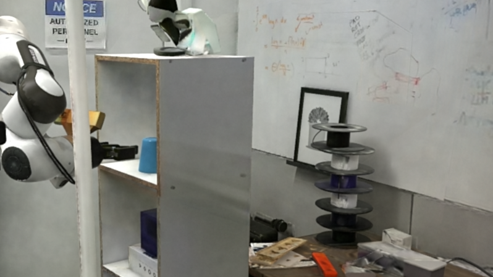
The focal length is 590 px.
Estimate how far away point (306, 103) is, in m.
2.534
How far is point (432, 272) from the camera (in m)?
1.812
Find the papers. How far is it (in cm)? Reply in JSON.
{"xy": [299, 260], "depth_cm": 200.7}
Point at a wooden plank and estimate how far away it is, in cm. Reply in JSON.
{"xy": [274, 254], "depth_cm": 198.3}
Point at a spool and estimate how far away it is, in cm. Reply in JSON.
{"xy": [328, 203], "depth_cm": 221.5}
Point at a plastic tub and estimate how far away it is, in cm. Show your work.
Pixel: (390, 260)
Endpoints: (358, 246), (443, 276)
Span in pixels = sqrt((443 - 358)**2 + (276 - 246)**2) = 90 px
Actual span ~ 28.1 cm
Distance from the camera = focal length * actual span / span in pixels = 590 * 28.1 / 90 = 184.2 cm
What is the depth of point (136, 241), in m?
1.775
